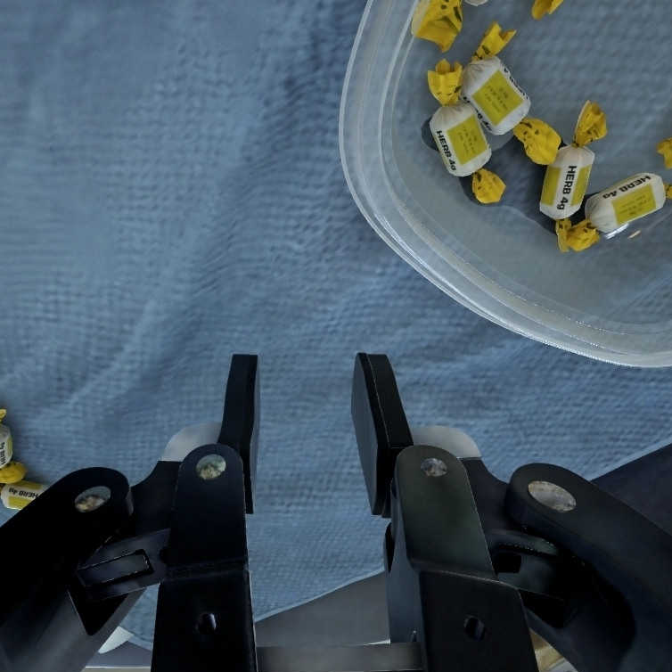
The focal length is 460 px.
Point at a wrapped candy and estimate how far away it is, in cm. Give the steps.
Position in the image: (575, 171)
Opposite edges: (547, 167), (588, 180)
Apparent span = √((588 - 547)² + (180 - 167)²) = 43 px
Real span ≈ 1.6 cm
Depth = focal length × real span / apparent span = 460 × 1.6 / 43 = 17.1 cm
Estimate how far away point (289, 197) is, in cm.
18.5
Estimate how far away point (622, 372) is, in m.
0.230
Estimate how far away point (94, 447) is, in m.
0.247
